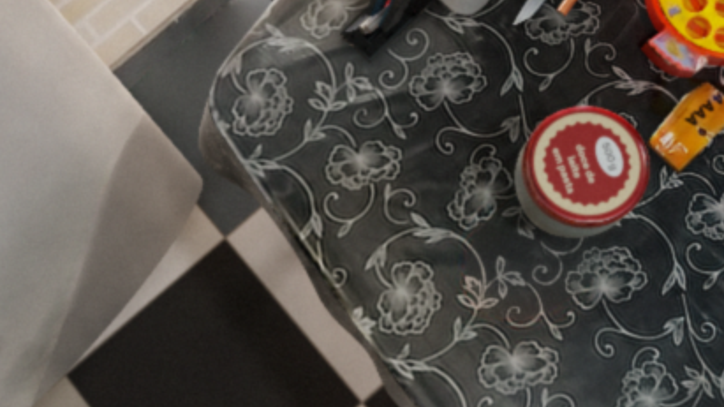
Input: Need to know the nearer one: the spot at pixel column 51, row 251 or the spot at pixel column 418, row 71.
Output: The spot at pixel column 418, row 71
Input: Need to know the nearer one: the spot at pixel column 4, row 363 or the spot at pixel column 14, row 145.
Output: The spot at pixel column 14, row 145
Input: Need to know the nearer one: the spot at pixel column 323, row 339 or the spot at pixel column 22, row 310.
Output: The spot at pixel column 22, row 310
Input: From where this photo was taken, how far away is the spot at pixel column 622, row 399?
Output: 1.16 metres
Input: Q: distance between the spot at pixel column 51, row 251 and the spot at pixel column 14, row 145?
Output: 0.30 metres
